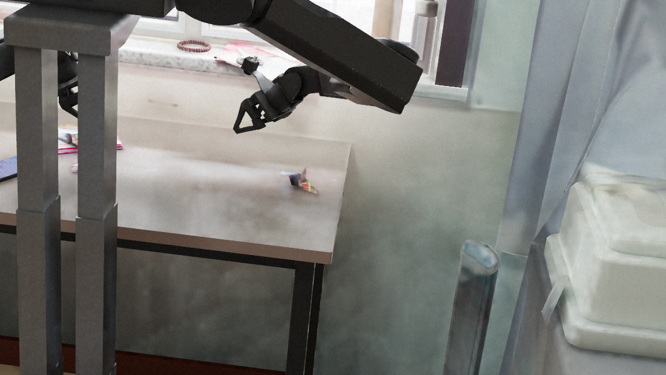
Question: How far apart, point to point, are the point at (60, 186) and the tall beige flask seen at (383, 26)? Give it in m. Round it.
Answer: 0.8

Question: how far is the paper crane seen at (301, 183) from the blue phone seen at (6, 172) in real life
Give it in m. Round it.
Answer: 0.6

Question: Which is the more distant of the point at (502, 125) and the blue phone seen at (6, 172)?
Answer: point at (502, 125)

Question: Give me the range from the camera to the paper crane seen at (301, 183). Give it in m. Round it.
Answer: 2.1

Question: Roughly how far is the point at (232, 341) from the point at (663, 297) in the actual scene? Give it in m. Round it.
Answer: 1.2

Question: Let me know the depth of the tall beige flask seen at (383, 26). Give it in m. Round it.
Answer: 2.3

